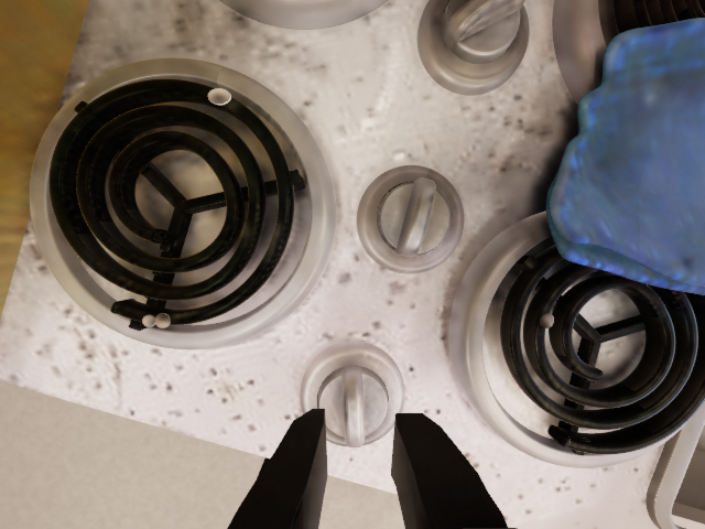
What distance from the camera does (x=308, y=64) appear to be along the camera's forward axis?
105mm

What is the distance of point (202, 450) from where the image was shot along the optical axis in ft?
2.388

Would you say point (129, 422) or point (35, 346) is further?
point (129, 422)

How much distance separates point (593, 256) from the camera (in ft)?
0.289

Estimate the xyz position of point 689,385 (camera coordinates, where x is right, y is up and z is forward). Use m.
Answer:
(0.159, -0.057, 0.100)

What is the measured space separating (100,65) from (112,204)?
0.077 metres

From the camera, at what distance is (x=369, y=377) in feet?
0.330

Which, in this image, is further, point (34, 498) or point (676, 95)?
point (34, 498)

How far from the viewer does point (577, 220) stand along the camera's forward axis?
8.8 centimetres

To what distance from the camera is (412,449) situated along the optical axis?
0.205 feet

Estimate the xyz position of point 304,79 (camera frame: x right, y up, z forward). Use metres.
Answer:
(-0.024, 0.091, 0.105)

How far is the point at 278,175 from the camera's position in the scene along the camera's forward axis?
8.8 centimetres

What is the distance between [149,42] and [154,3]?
0.060 ft

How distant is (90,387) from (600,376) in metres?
0.247

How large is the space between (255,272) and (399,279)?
0.226 feet

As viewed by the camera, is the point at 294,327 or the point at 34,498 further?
the point at 34,498

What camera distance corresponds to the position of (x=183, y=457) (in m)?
0.727
